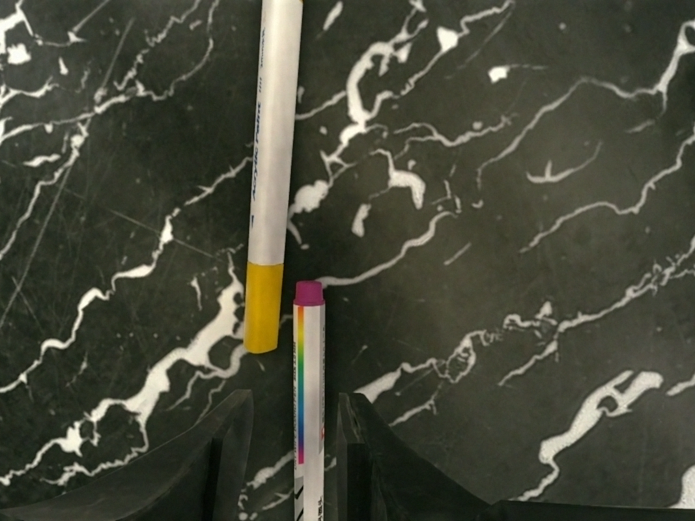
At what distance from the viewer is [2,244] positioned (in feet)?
0.541

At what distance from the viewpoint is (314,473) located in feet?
0.540

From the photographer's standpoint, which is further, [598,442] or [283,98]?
[598,442]

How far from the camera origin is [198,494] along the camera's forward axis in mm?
94

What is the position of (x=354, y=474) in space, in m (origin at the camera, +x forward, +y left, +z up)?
(0.100, -0.001, -0.045)

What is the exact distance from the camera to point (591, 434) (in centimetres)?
17.7

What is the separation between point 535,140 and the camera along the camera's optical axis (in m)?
0.167

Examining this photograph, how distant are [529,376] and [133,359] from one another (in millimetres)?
144

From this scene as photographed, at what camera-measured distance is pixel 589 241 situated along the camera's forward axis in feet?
0.559

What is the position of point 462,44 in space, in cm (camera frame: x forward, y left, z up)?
(16.3, -3.9, 7.4)

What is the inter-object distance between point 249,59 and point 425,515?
148mm

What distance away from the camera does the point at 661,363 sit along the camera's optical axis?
0.575 feet

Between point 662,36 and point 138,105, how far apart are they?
0.592 ft

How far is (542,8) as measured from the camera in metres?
0.163

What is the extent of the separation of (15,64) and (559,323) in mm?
210
